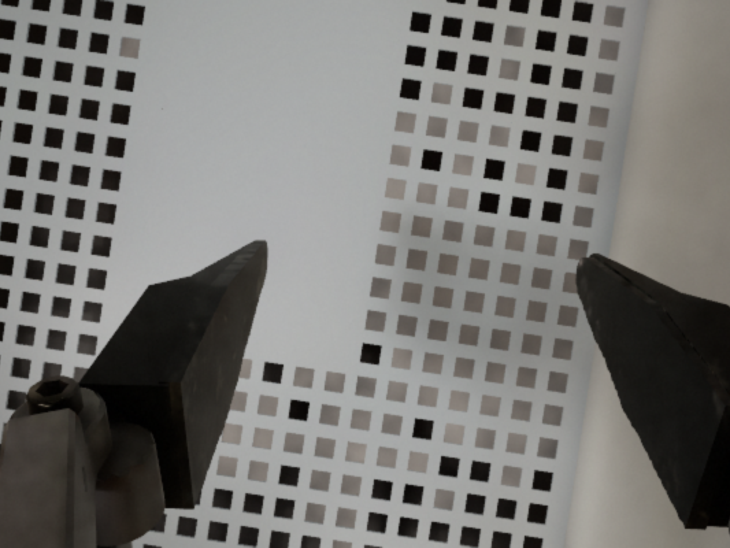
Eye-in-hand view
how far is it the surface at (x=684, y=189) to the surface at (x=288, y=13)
roughly 0.131 m
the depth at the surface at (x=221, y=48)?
The depth is 0.209 m.
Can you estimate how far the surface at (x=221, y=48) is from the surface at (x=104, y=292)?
My estimate is 0.087 m.
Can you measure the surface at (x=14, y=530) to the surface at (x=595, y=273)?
Estimated: 0.106 m.
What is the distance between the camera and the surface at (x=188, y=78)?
It's about 0.209 m away.
